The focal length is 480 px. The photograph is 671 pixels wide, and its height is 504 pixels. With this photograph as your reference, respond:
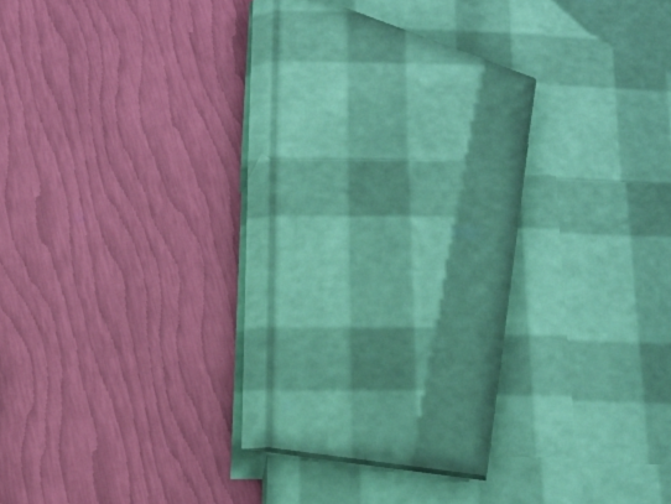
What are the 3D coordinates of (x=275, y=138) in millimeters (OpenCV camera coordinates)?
(-15, -25, 120)

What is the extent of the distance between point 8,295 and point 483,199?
0.115m

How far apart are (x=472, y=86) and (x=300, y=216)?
5.4cm

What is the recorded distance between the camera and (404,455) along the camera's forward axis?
0.096m

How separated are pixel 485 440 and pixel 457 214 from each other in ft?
0.168

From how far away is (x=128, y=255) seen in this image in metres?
0.116

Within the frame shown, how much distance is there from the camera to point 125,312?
111 mm

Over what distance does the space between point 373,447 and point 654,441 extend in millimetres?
64

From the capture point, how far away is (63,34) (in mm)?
136

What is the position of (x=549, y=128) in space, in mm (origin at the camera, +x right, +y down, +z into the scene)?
(53, -29, 131)

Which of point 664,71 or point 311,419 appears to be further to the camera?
point 664,71

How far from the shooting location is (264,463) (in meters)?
0.098

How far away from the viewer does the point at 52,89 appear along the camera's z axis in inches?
5.13

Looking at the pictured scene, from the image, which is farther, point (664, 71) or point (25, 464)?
point (664, 71)

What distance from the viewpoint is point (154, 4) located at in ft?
0.463

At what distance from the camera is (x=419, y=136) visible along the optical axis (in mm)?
123

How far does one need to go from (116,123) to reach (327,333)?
0.255 feet

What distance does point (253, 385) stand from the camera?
101 mm

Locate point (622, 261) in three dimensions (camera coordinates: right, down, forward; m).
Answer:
(0.068, 0.004, 0.120)

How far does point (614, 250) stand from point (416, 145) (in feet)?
0.177
